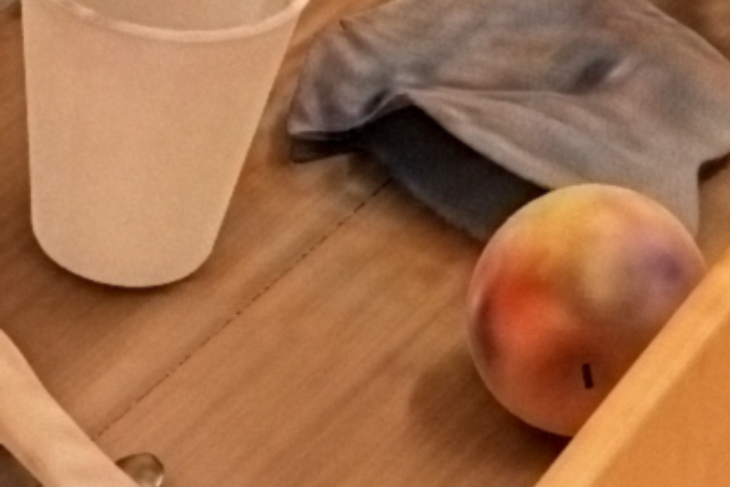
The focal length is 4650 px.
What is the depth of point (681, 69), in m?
1.507
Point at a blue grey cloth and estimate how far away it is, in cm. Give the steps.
Location: (525, 44)
Edges: (344, 18), (704, 172)
Size in pixels = sqrt((704 - 344)^2 + (172 - 18)^2) = 392 px
Real size: about 12.9 cm
Depth = focal length * real size / size in pixels = 4650 * 12.9 / 392 = 153.0 cm
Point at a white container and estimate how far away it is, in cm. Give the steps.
Location: (122, 86)
Edges: (25, 86), (277, 69)
Size in pixels = sqrt((277 - 25)^2 + (86 - 69)^2) = 253 px
Real size: about 7.4 cm
Depth = focal length * real size / size in pixels = 4650 * 7.4 / 253 = 136.0 cm
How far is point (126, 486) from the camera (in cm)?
125.5
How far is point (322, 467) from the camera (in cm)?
132.4
